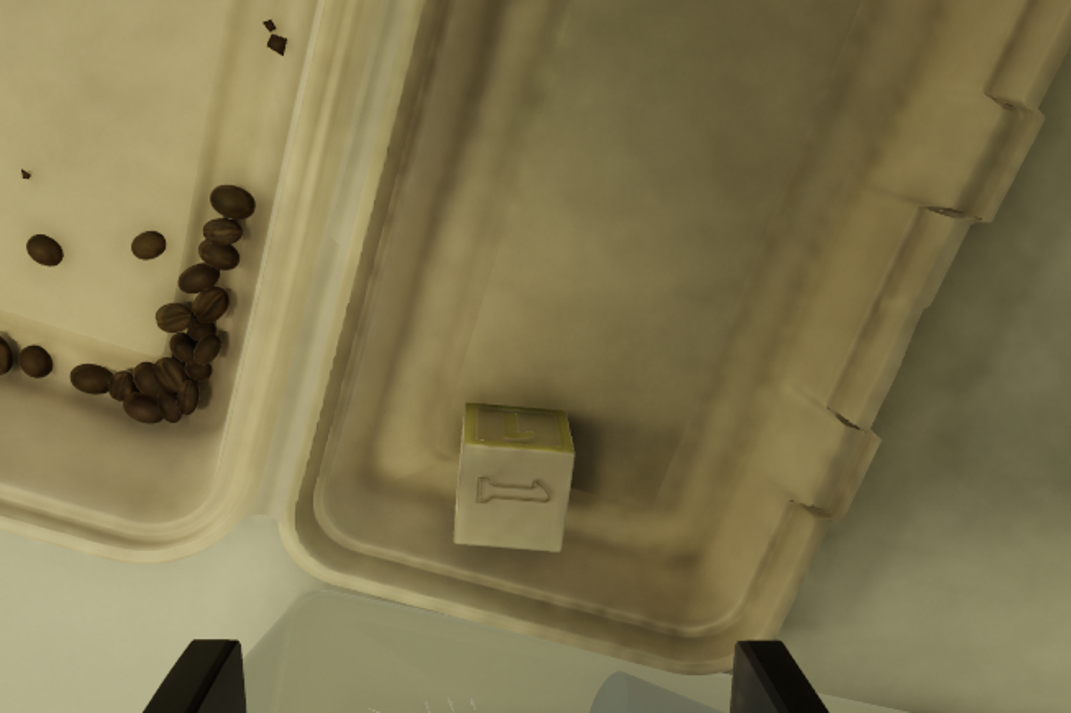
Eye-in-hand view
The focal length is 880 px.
[request] the square block at (494,464) how wide
Roughly is fine.
[reply] 3 cm
[request] Give the depth of the square block at (494,464) relative to the camera. Roughly is fine.
[reply] 23 cm
